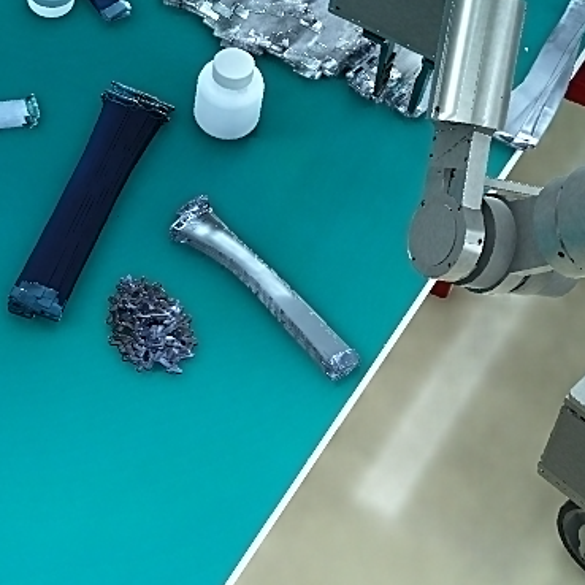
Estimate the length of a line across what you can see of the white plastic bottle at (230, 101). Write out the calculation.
Real span ≈ 6.6 cm
Edges: (196, 96), (261, 107)
Apparent span = √((261 - 196)² + (107 - 96)²) = 66 px
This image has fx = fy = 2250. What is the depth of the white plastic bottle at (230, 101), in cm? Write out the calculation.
Distance = focal length · real span / apparent span = 2250 · 6.6 / 66 = 225.0 cm
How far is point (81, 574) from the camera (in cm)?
197.8
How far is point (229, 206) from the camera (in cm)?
220.9
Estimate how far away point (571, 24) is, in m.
2.355
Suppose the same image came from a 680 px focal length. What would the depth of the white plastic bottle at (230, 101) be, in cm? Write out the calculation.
Distance = focal length · real span / apparent span = 680 · 6.6 / 66 = 68.0 cm
